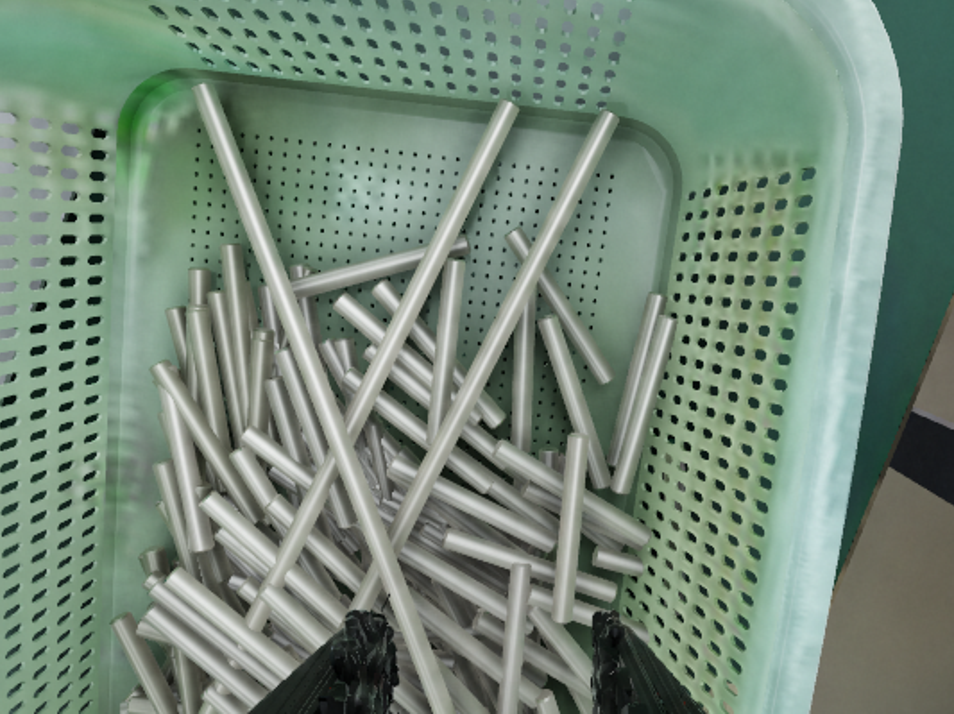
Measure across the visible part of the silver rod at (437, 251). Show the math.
Actual size: about 10.3 cm
Edges: (348, 433), (511, 100)
Apparent size = sqrt((511 - 348)^2 + (433 - 100)^2) = 371 px
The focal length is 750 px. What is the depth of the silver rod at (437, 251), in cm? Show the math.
Distance from the camera = focal length * actual size / apparent size = 750 * 10.3 / 371 = 20.8 cm
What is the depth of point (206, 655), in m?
0.217
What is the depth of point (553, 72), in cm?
19.5
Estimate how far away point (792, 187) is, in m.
0.171
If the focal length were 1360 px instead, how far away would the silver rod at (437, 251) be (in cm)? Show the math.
Distance from the camera = focal length * actual size / apparent size = 1360 * 10.3 / 371 = 37.8 cm
